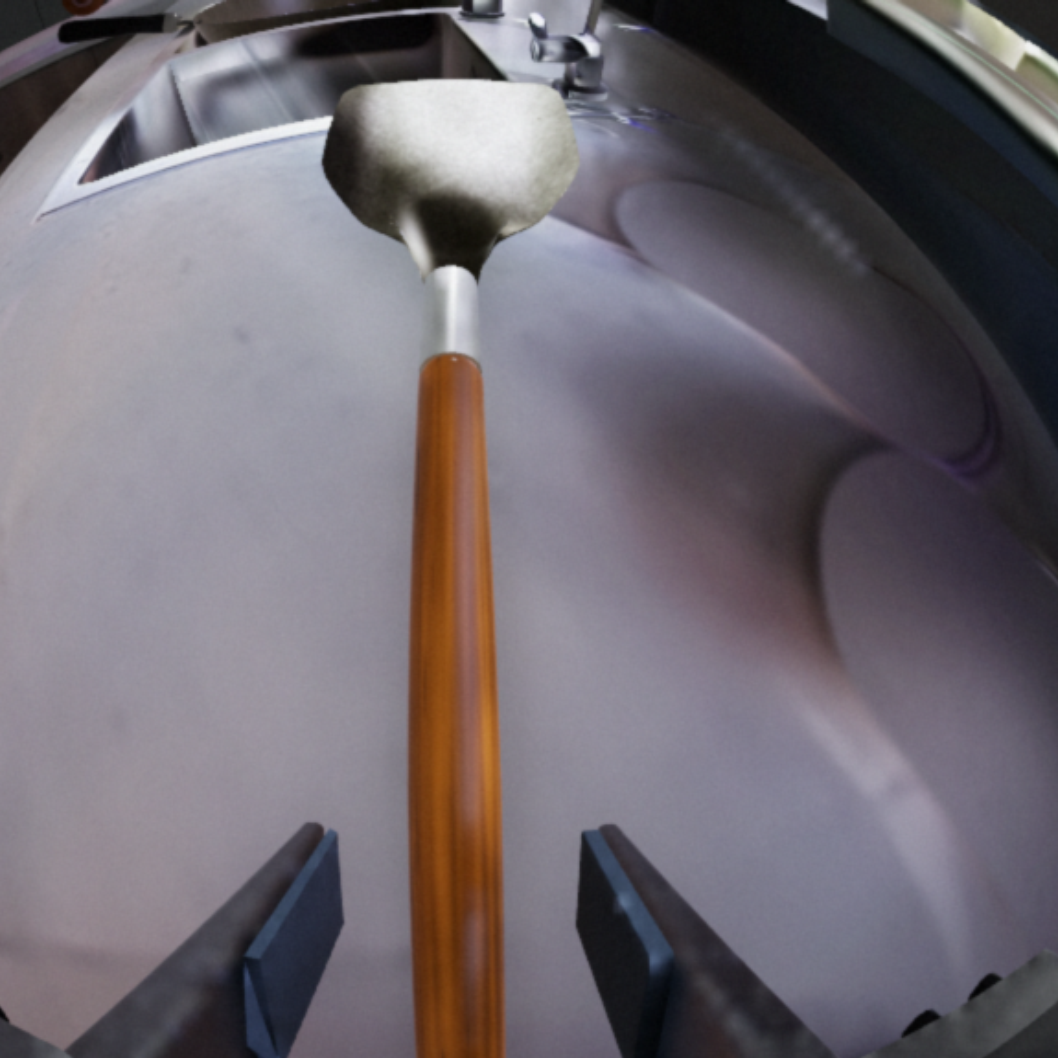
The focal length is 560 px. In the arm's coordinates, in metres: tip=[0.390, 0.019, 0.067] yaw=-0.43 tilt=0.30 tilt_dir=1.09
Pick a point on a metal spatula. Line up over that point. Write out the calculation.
Metal spatula: pixel (494, 142)
Going straight down, the gripper lands at: (460, 871)
Offset right in the picture: about 0.011 m
Offset up in the picture: about 0.254 m
Picture right, in the arm's axes = (cos(yaw), sin(yaw)) = (cos(-0.43), sin(-0.43)) = (0.909, -0.417)
Picture up, in the arm's axes = (-sin(yaw), cos(yaw)) = (0.417, 0.909)
Move = offset right * picture right + offset up * picture up = 0.011 * (0.909, -0.417) + 0.254 * (0.417, 0.909) = (0.116, 0.226) m
Target = tip + move = (0.390, 0.019) + (0.116, 0.226) = (0.506, 0.245) m
Length of the move = sqrt(0.116^2 + 0.226^2) = 0.254 m
Lined up already (within 0.02 m)? 0.254 >= 0.02, so no
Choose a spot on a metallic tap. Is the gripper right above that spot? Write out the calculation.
Metallic tap: pixel (576, 87)
Going straight down, the gripper lands at: (460, 871)
Offset right in the picture: about 0.074 m
Offset up in the picture: about 0.415 m
Picture right, in the arm's axes = (cos(yaw), sin(yaw)) = (cos(-0.43), sin(-0.43)) = (0.909, -0.417)
Picture up, in the arm's axes = (-sin(yaw), cos(yaw)) = (0.417, 0.909)
Move = offset right * picture right + offset up * picture up = 0.074 * (0.909, -0.417) + 0.415 * (0.417, 0.909) = (0.240, 0.346) m
Target = tip + move = (0.390, 0.019) + (0.240, 0.346) = (0.630, 0.365) m
Length of the move = sqrt(0.240^2 + 0.346^2) = 0.421 m
Lined up (within 0.02 m)? 0.421 >= 0.02, so no
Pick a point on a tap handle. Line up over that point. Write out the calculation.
Tap handle: pixel (562, 54)
Going straight down, the gripper lands at: (460, 871)
Offset right in the picture: about 0.061 m
Offset up in the picture: about 0.413 m
Picture right, in the arm's axes = (cos(yaw), sin(yaw)) = (cos(-0.43), sin(-0.43)) = (0.909, -0.417)
Picture up, in the arm's axes = (-sin(yaw), cos(yaw)) = (0.417, 0.909)
Move = offset right * picture right + offset up * picture up = 0.061 * (0.909, -0.417) + 0.413 * (0.417, 0.909) = (0.228, 0.350) m
Target = tip + move = (0.390, 0.019) + (0.228, 0.350) = (0.618, 0.369) m
Length of the move = sqrt(0.228^2 + 0.350^2) = 0.418 m
Lined up already (within 0.02 m)? 0.418 >= 0.02, so no
